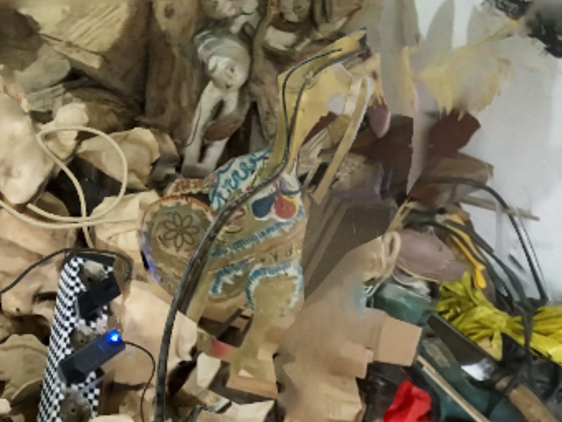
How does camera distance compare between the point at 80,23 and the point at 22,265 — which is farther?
the point at 80,23

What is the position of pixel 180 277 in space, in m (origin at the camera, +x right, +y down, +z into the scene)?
(-0.089, 0.059, 0.701)

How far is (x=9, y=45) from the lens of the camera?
48.88 inches

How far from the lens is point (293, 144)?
2.271 feet

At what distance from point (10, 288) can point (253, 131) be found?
1.871ft

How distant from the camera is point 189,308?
0.704 meters

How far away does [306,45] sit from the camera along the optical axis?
124.2 centimetres

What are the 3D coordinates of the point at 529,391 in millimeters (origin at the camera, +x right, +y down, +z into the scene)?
(356, 258, 1156)

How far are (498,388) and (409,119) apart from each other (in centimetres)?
44.3

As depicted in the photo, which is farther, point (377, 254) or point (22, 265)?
point (377, 254)

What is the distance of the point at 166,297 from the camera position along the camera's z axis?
2.291 ft

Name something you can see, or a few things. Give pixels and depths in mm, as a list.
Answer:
- black electronic box (104, 348): 842 mm

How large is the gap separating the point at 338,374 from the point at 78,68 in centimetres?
66.9

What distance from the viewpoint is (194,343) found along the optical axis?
3.256 feet

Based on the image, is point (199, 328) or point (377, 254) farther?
point (377, 254)

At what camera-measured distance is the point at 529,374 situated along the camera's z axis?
3.857 feet

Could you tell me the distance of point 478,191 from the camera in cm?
133.7

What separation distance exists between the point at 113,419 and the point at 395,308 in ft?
1.621
